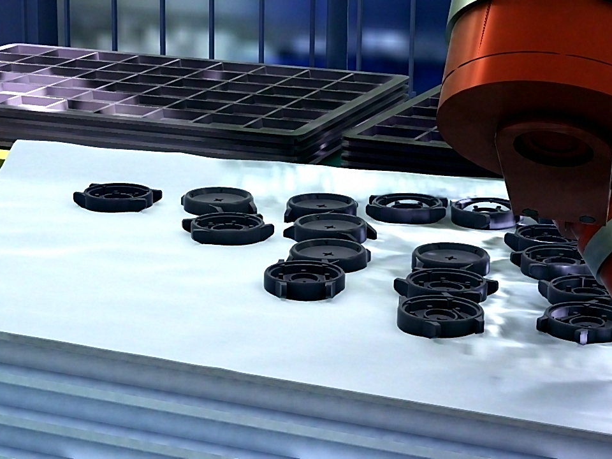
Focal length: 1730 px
| the watch case seen at x=561, y=315 ↔ the surface at x=608, y=262 distance (cm) | 15.2 |
| the surface at x=220, y=292 vs the surface at x=512, y=393 farther | surface at x=220, y=292 |
| est. distance the surface at x=512, y=393 to the surface at x=220, y=292 (cm) | 21.5 |
| measured depth of the watch case seen at x=561, y=315 (cm) | 97.8 |
| camera depth of the surface at x=102, y=344 (cm) | 94.2 |
